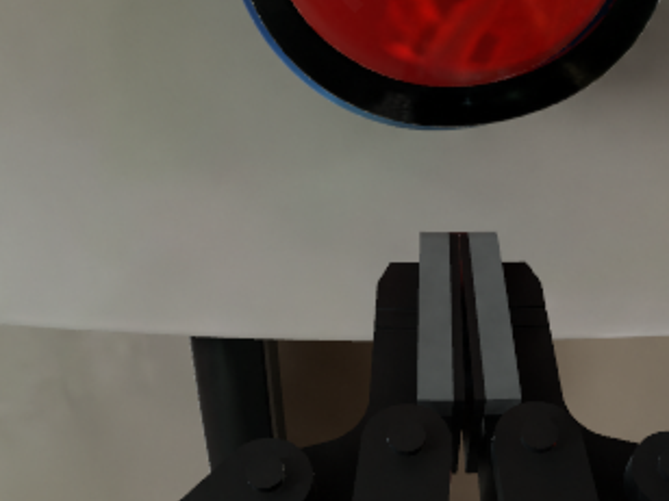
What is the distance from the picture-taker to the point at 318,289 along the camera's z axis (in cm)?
29.1

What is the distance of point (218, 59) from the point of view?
26.2 cm

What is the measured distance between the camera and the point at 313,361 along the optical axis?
45.41 inches

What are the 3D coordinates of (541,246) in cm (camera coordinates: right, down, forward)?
(8.0, -0.1, 27.5)

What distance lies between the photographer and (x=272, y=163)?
0.27 meters

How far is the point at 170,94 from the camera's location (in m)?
0.27

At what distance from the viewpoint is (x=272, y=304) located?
0.30 meters

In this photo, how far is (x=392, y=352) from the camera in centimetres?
11.1

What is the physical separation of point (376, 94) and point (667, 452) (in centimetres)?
10.0

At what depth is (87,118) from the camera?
0.28 metres

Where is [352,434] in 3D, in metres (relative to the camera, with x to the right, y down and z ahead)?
(0.002, 0.026, 0.101)

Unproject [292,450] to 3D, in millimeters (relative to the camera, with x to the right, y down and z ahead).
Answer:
(-6, 26, 94)

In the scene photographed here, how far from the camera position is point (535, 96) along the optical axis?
155 millimetres
